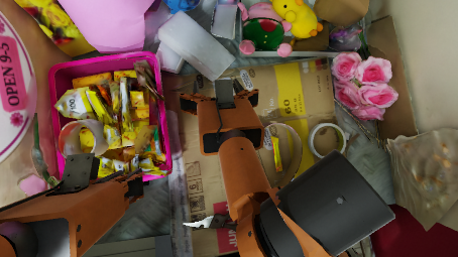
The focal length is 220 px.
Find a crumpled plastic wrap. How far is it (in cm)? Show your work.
Pixel: (428, 176)
Opposite edges: (429, 130), (444, 214)
Span in the image = √((444 - 429)² + (214 - 130)²) = 85 px
Real span ≈ 17.4 cm
Distance = focal length · real span / span in the image = 220 · 17.4 / 85 = 45.0 cm
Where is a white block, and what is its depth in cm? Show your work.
Pixel: (221, 19)
Opposite edges: (222, 37), (224, 5)
Span in the image = √((224 - 222)² + (37 - 5)²) = 32 px
Real span ≈ 7.9 cm
Distance = focal length · real span / span in the image = 220 · 7.9 / 32 = 54.3 cm
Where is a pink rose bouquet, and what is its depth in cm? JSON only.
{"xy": [356, 84], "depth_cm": 58.0}
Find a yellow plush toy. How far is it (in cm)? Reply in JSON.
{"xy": [303, 15], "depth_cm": 52.0}
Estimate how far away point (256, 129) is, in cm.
27.9
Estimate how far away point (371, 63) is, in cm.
52.2
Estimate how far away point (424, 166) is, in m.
0.483
